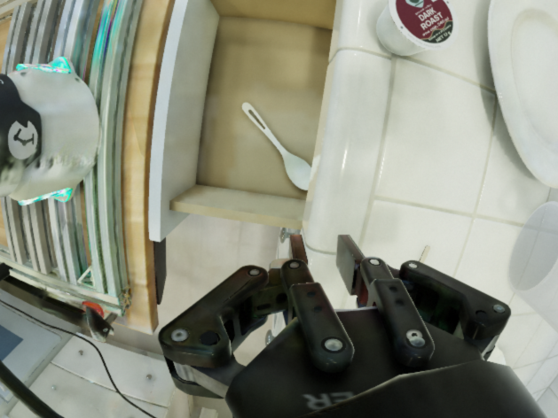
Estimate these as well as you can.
the small coffee pod at column 396, row 24 distance from lens	12.6 cm
the spoon at column 294, row 164 ↔ the small coffee pod at column 396, row 24 distance	26.6 cm
the spoon at column 294, row 164 distance from lens	38.4 cm
estimated depth of the point at column 296, row 393	6.0 cm
the point at column 514, row 387 depth	3.0 cm
camera range to the point at column 347, row 42	17.2 cm
